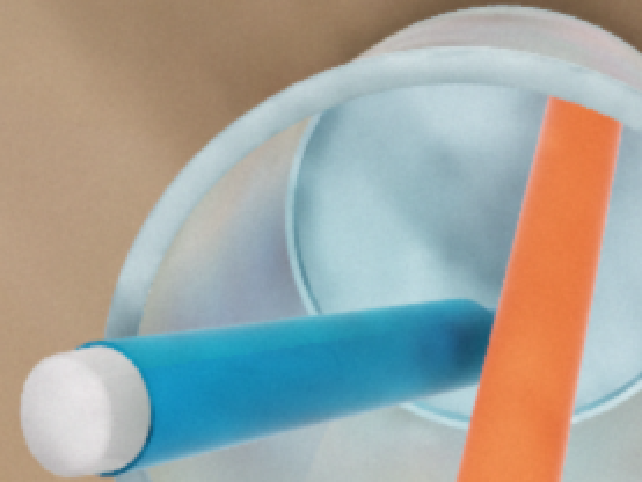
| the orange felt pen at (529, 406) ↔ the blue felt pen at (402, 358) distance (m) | 0.020 |
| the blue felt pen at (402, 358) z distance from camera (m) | 0.191 |
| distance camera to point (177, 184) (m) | 0.157 |
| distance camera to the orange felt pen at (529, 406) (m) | 0.185 |
